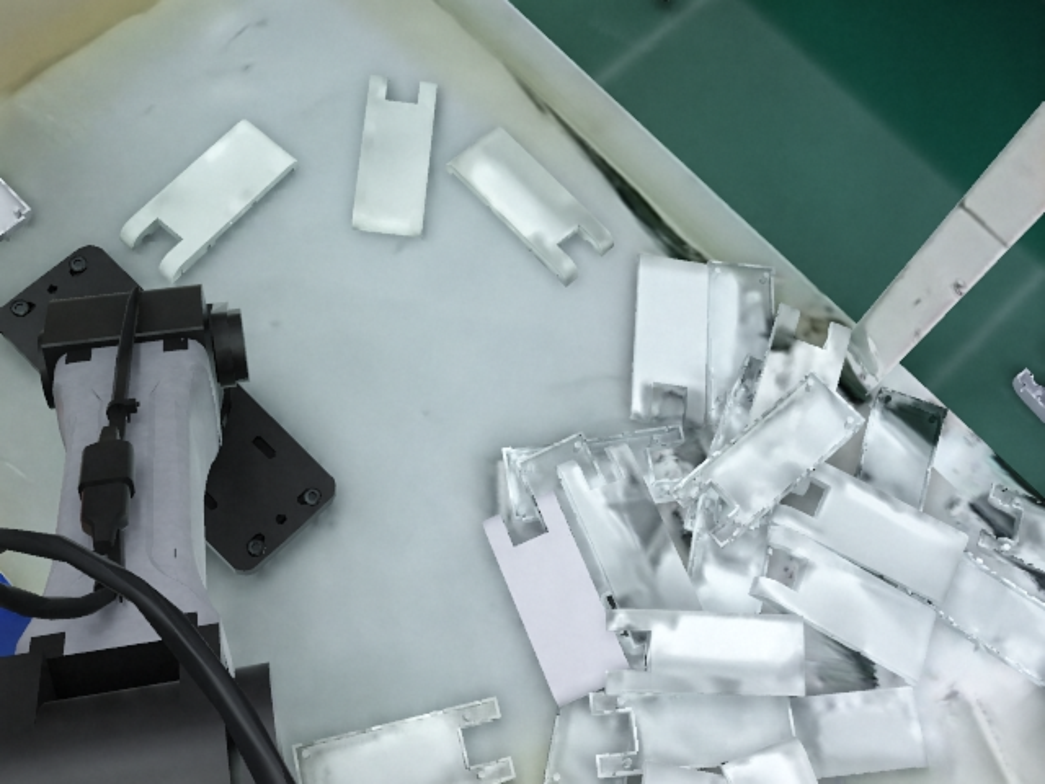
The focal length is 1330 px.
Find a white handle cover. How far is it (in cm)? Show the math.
Pixel: (572, 672)
Edge pixels: (530, 540), (595, 690)
Apparent span = sqrt((595 - 530)^2 + (690 - 540)^2) = 163 px
Physical span ≈ 8.3 cm
Distance = focal length * physical span / apparent span = 1330 * 8.3 / 163 = 67.7 cm
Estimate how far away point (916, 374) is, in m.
0.813
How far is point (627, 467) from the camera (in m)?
0.712
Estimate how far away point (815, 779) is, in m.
0.665
